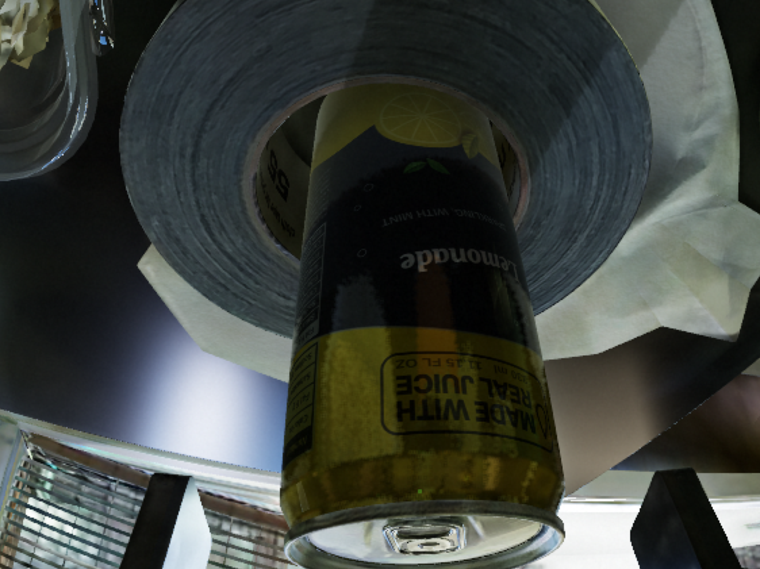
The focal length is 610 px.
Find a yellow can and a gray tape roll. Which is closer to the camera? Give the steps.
Yellow can: at (394, 257), depth ≈ 12.3 cm
Gray tape roll: at (185, 116), depth ≈ 15.0 cm
Compare the depths: 12.3 < 15.0
Answer: yellow can
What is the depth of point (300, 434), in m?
0.107
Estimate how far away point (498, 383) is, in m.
0.105
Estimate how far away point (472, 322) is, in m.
0.113
